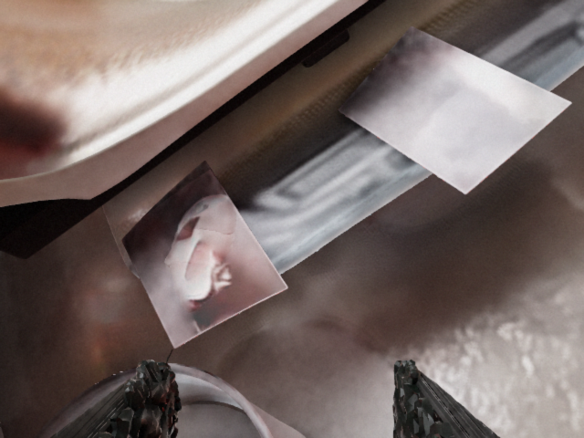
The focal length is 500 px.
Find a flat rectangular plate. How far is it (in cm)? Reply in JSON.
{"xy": [140, 244], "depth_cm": 42.4}
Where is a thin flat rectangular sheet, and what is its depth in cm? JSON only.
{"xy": [444, 109], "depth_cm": 38.4}
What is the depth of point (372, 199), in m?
0.400
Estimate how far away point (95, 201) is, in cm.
38.4
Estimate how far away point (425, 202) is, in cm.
78.4
